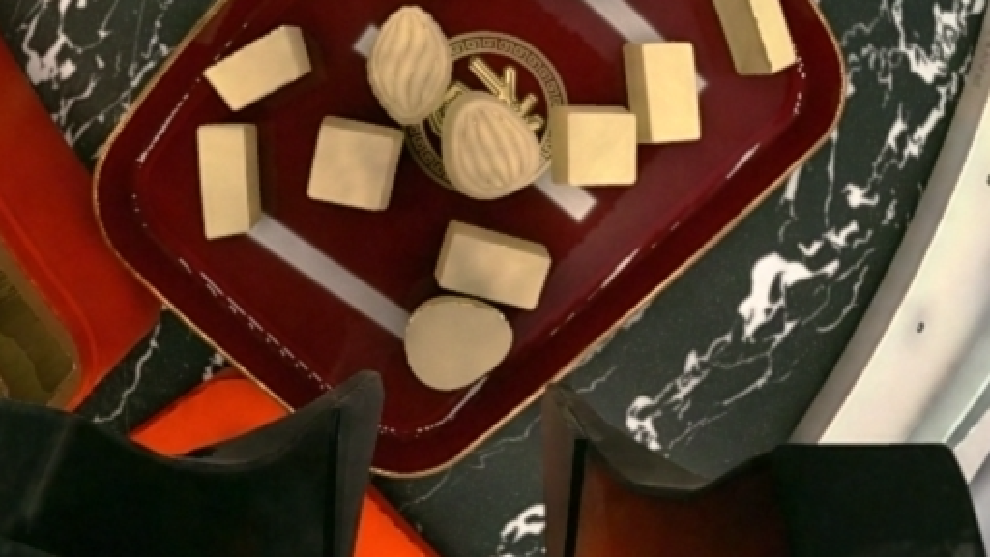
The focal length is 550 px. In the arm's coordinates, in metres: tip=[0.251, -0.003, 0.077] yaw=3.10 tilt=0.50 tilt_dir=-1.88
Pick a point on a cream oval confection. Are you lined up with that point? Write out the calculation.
Cream oval confection: pixel (416, 60)
Spot straight below the gripper: (455, 312)
Offset right in the image ≈ -0.014 m
Offset up in the image ≈ 0.079 m
Image right, in the arm's axes = (cos(yaw), sin(yaw)) = (cos(3.10), sin(3.10)) = (-0.999, 0.042)
Image up, in the arm's axes = (-sin(yaw), cos(yaw)) = (-0.042, -0.999)
Move = offset right * image right + offset up * image up = -0.014 * (-0.999, 0.042) + 0.079 * (-0.042, -0.999) = (0.011, -0.080) m
Goal = tip + move = (0.251, -0.003) + (0.011, -0.080) = (0.262, -0.083) m
Distance to move = sqrt(0.011^2 + (-0.080)^2) = 0.081 m
Lined up (within 0.02 m)? 0.081 >= 0.02, so no
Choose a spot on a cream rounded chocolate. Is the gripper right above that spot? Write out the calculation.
Cream rounded chocolate: pixel (434, 339)
Spot straight below the gripper: (455, 312)
Offset right in the image ≈ -0.007 m
Offset up in the image ≈ -0.010 m
Image right, in the arm's axes = (cos(yaw), sin(yaw)) = (cos(3.10), sin(3.10)) = (-0.999, 0.042)
Image up, in the arm's axes = (-sin(yaw), cos(yaw)) = (-0.042, -0.999)
Move = offset right * image right + offset up * image up = -0.007 * (-0.999, 0.042) + (-0.010) * (-0.042, -0.999) = (0.007, 0.010) m
Goal = tip + move = (0.251, -0.003) + (0.007, 0.010) = (0.258, 0.007) m
Distance to move = sqrt(0.007^2 + 0.010^2) = 0.012 m
Lined up (within 0.02 m)? 0.012 < 0.02, so yes
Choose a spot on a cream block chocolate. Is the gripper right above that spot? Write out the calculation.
Cream block chocolate: pixel (474, 262)
Spot straight below the gripper: (455, 312)
Offset right in the image ≈ 0.006 m
Offset up in the image ≈ 0.016 m
Image right, in the arm's axes = (cos(yaw), sin(yaw)) = (cos(3.10), sin(3.10)) = (-0.999, 0.042)
Image up, in the arm's axes = (-sin(yaw), cos(yaw)) = (-0.042, -0.999)
Move = offset right * image right + offset up * image up = 0.006 * (-0.999, 0.042) + 0.016 * (-0.042, -0.999) = (-0.007, -0.016) m
Goal = tip + move = (0.251, -0.003) + (-0.007, -0.016) = (0.244, -0.019) m
Distance to move = sqrt((-0.007)^2 + (-0.016)^2) = 0.017 m
Lined up (within 0.02 m)? 0.017 < 0.02, so yes
